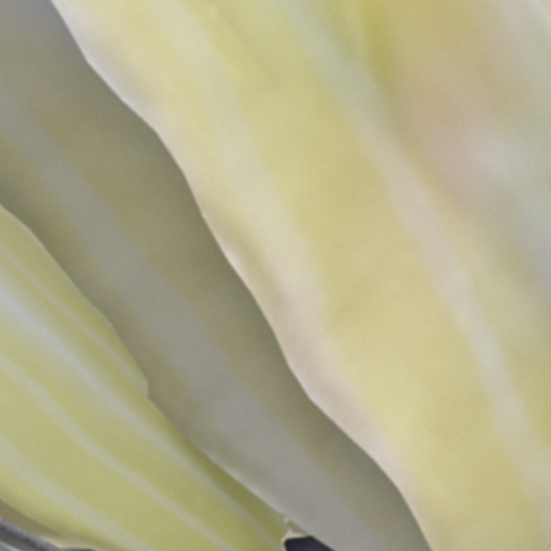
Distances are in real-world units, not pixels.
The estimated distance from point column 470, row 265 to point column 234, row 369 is 0.02 m.
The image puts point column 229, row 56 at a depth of 0.07 m.
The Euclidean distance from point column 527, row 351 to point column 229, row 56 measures 0.03 m.
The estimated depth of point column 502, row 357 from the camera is 0.08 m.
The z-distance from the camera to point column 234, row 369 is 0.09 m.
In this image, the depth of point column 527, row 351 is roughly 0.09 m.
